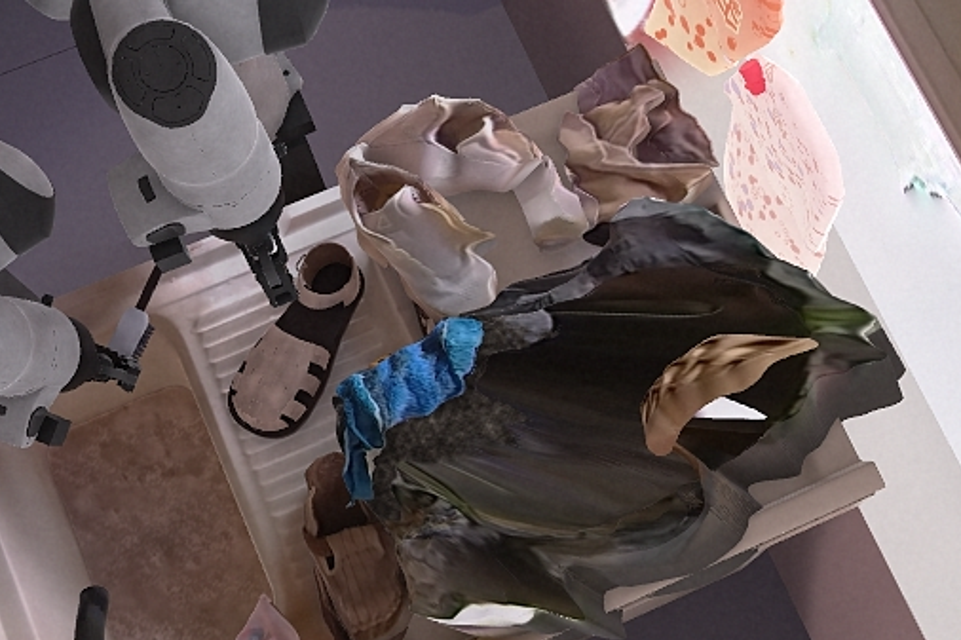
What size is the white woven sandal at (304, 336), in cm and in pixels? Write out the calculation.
Real size ≈ 23.8 cm
Edges: (252, 432), (351, 253)
Size in the image = √((351 − 252)² + (432 − 253)²) = 205 px
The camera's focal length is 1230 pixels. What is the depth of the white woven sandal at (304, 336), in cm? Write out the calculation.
Depth = focal length × real size / size in the image = 1230 × 23.8 / 205 = 142.8 cm
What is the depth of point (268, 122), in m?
1.46
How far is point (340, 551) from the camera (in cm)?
132.9
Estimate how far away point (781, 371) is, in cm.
130.3
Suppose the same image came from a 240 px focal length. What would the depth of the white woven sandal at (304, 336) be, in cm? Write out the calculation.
Depth = focal length × real size / size in the image = 240 × 23.8 / 205 = 27.9 cm
